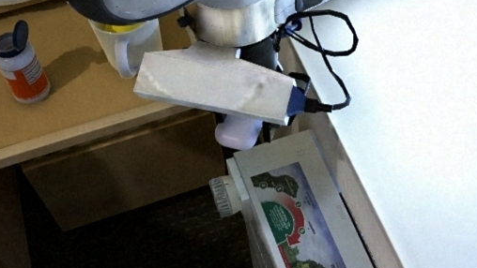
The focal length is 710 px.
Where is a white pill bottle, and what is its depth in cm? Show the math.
Pixel: (17, 59)
Opposite edges: (7, 32), (34, 103)
Size in the image = √((34 − 7)² + (103 − 32)²) = 76 px
Actual size ≈ 10.6 cm
Depth = focal length × actual size ÷ size in the image = 710 × 10.6 ÷ 76 = 99.0 cm
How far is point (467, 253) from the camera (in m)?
0.766
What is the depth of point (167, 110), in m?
0.991
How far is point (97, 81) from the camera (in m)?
1.021
